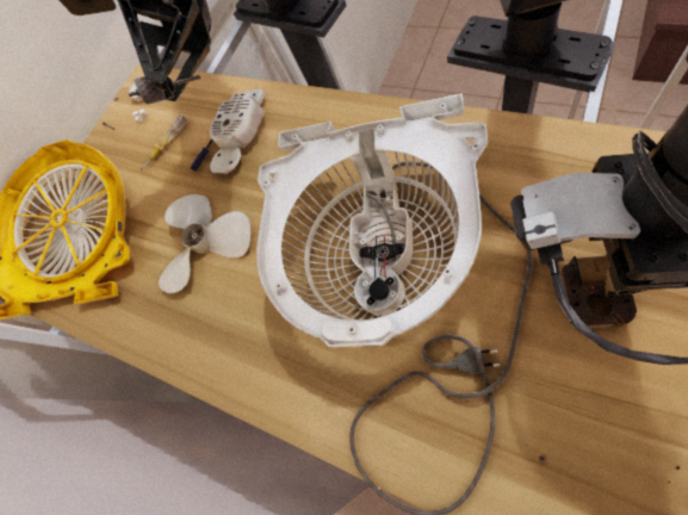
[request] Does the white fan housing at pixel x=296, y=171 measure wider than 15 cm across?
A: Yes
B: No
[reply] A
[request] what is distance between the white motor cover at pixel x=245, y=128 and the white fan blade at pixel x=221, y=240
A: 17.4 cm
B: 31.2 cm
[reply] A
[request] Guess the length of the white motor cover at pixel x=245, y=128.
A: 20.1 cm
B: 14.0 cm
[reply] B
